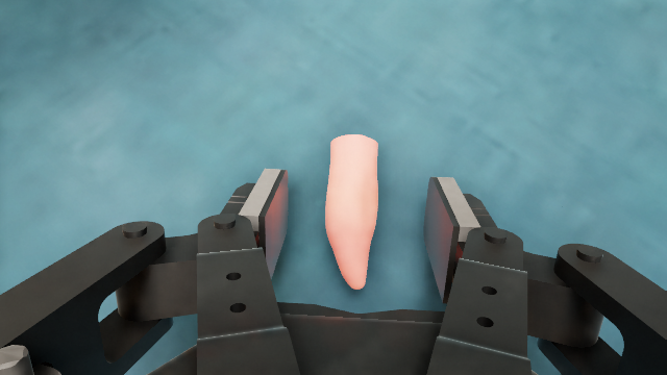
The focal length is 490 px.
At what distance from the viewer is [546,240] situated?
0.16 m

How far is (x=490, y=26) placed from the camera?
188 millimetres

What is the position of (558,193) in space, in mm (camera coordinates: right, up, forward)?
(75, -2, 165)

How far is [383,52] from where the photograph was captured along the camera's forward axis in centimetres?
18.4

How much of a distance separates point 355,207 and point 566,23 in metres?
0.12

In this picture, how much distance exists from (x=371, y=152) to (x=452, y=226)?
4.7cm

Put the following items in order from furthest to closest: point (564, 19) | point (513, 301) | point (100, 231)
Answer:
point (564, 19)
point (100, 231)
point (513, 301)

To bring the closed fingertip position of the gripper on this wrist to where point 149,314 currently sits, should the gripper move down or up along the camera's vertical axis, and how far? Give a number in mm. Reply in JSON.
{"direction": "down", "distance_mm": 22}

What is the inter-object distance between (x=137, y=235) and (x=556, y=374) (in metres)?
0.12

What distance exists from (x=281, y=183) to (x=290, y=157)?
2.9 cm

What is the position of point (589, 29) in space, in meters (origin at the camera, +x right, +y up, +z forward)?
(0.097, 0.060, 0.187)

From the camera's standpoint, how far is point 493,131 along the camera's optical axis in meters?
0.17

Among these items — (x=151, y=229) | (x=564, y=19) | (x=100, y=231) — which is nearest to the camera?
(x=151, y=229)

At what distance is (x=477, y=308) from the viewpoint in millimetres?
77

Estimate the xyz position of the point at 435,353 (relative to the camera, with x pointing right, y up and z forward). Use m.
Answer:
(0.013, -0.021, 0.063)

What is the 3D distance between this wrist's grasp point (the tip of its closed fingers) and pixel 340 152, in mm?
18

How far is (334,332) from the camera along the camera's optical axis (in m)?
0.08

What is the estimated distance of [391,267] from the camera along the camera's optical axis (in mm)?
157

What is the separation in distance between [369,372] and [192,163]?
0.12 metres

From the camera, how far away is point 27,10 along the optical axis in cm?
19.3

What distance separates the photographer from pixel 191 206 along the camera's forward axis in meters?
0.16

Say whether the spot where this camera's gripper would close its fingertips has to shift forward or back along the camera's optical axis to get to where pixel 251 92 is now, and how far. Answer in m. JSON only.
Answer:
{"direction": "forward", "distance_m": 0.028}

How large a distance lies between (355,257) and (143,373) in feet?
0.24

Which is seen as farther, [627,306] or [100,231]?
[100,231]

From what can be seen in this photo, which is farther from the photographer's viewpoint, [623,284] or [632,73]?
[632,73]

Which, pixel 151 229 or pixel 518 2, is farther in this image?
pixel 518 2

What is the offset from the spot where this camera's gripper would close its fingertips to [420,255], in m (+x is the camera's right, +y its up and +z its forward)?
(0.021, -0.016, 0.006)
